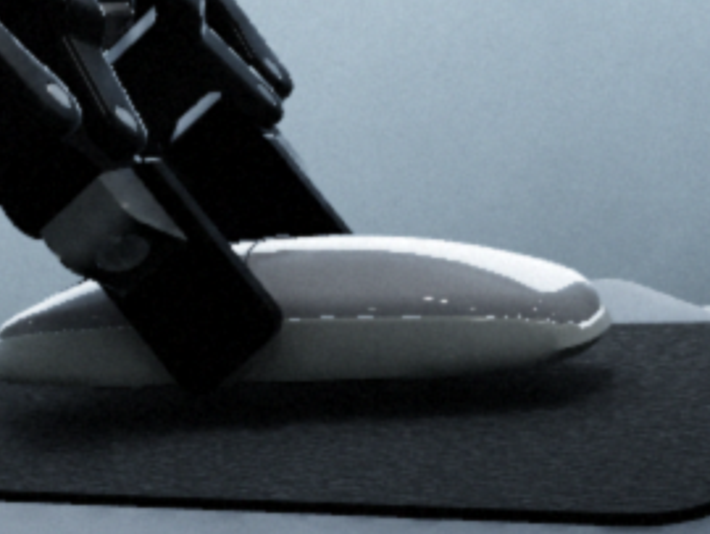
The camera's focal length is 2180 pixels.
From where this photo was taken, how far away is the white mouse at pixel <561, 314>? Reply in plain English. Maybe 37.6 centimeters.
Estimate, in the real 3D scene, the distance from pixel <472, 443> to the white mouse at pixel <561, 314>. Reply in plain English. Best guess: 3.9 centimeters.
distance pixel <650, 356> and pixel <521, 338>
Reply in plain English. It comes to 5.6 centimeters.
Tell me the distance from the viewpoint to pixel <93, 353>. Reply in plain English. The depth is 38.7 centimeters.
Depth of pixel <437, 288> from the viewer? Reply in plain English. 37.3 centimeters.
